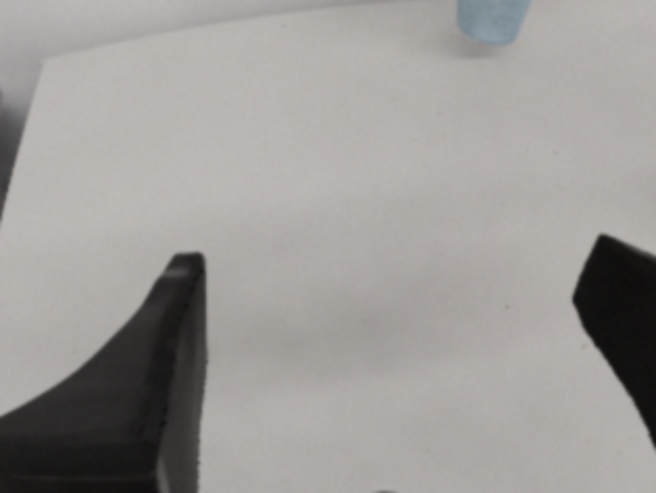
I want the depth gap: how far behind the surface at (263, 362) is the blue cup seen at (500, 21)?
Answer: 10.9 cm.
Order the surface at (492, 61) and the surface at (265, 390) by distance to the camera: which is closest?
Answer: The surface at (265, 390).
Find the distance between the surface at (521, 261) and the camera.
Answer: 33.3 cm.
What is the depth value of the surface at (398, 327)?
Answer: 30.5 cm.
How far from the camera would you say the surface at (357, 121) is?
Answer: 41.4 cm.
